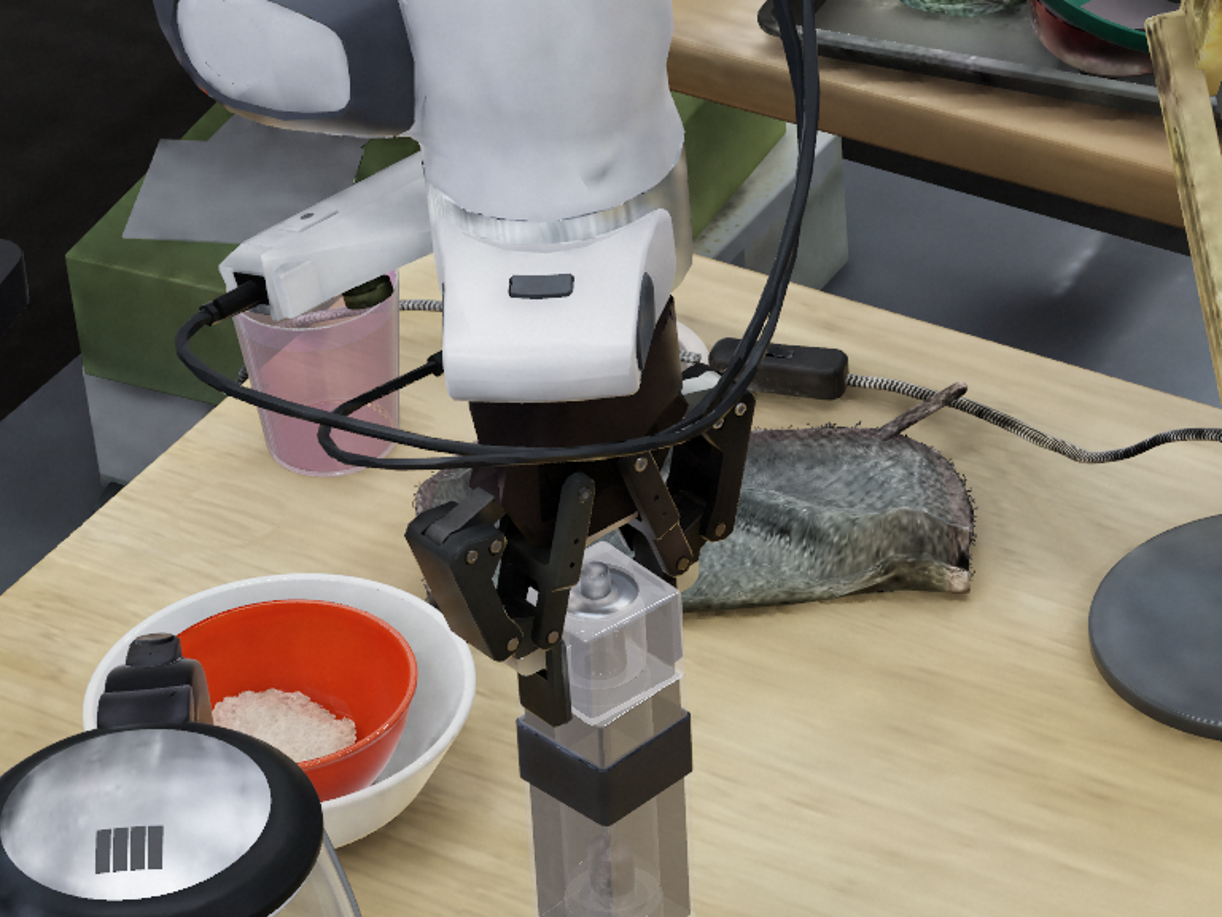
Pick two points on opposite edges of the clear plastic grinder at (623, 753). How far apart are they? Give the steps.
True size ≈ 6.3 cm
Edges: (518, 761), (692, 749)
Apparent size = √((692 − 518)² + (761 − 749)²) = 174 px
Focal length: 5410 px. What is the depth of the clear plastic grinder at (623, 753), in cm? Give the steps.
Distance = focal length × true size / apparent size = 5410 × 6.3 / 174 = 195.9 cm
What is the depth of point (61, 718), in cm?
224.4
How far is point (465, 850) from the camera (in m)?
2.151
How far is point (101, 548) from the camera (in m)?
2.334
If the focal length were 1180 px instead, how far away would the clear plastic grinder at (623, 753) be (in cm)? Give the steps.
Distance = focal length × true size / apparent size = 1180 × 6.3 / 174 = 42.7 cm
